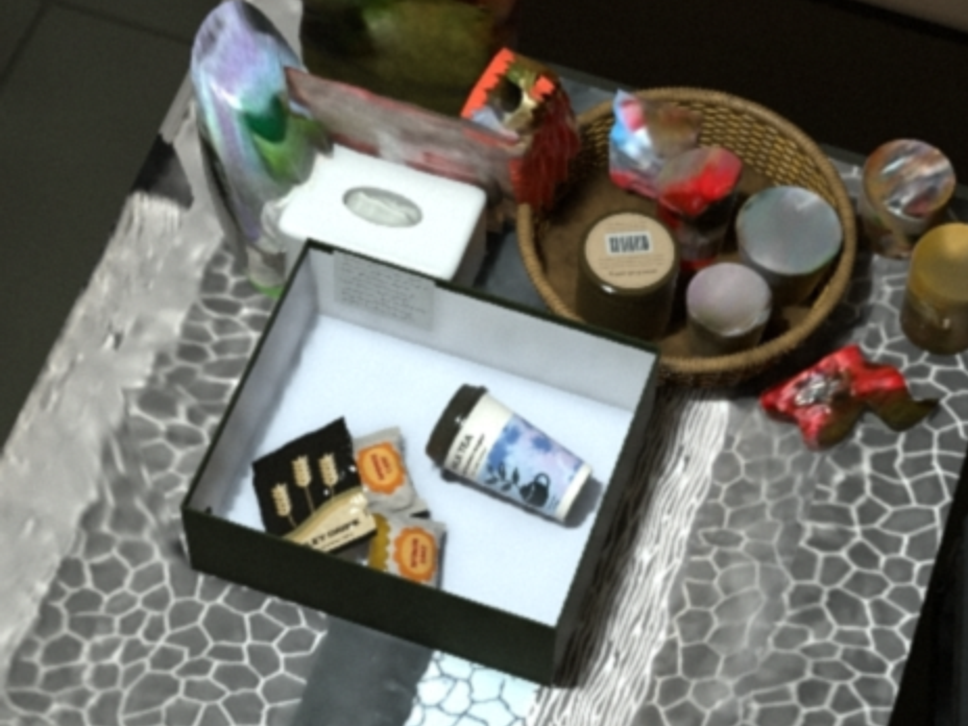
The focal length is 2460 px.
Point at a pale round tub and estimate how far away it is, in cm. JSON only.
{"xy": [785, 245], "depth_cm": 223.9}
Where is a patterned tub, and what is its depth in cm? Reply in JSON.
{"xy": [906, 192], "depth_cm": 228.3}
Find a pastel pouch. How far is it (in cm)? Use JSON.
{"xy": [243, 138], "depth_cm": 226.2}
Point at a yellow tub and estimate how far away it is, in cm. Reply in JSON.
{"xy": [929, 313], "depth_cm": 223.7}
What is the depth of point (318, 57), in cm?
233.3
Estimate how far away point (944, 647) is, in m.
2.303
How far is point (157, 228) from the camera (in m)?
2.331
